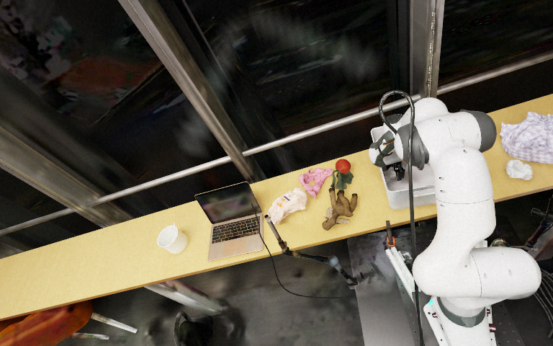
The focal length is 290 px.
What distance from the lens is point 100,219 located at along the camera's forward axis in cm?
189.5

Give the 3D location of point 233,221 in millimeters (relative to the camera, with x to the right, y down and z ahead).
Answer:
(-231, 262, 1546)

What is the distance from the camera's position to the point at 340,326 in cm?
174.8

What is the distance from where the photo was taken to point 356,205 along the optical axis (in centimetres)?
136.4

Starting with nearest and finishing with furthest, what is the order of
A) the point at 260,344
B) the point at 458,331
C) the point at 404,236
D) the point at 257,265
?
the point at 458,331 < the point at 404,236 < the point at 260,344 < the point at 257,265

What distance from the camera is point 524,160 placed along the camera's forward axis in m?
1.222

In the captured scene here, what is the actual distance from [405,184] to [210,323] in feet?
5.277

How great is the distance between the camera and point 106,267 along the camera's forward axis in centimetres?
167.4

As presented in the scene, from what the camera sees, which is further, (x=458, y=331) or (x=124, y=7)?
(x=124, y=7)

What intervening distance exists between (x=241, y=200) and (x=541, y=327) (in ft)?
3.974

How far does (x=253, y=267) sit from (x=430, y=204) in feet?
4.589

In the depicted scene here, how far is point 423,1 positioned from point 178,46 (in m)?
0.969

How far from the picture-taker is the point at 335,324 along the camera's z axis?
1767mm

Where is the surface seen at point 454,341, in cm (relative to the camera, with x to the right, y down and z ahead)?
(51.0, 48.1, 82.0)

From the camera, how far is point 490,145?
2.157ft

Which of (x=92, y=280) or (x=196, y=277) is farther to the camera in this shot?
(x=196, y=277)

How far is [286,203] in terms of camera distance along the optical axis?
4.550ft
